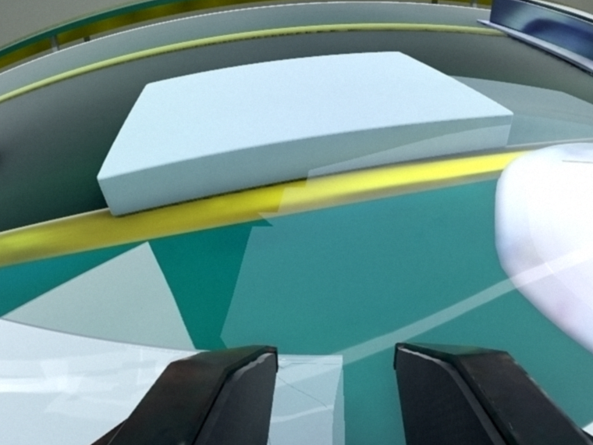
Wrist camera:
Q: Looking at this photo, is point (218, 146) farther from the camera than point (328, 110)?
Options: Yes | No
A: No
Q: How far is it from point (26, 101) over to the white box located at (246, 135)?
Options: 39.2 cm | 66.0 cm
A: 39.2 cm
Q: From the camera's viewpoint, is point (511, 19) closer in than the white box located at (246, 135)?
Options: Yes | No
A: No
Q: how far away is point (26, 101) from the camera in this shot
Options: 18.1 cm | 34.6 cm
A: 34.6 cm
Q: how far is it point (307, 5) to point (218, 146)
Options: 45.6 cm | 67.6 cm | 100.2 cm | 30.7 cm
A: 67.6 cm
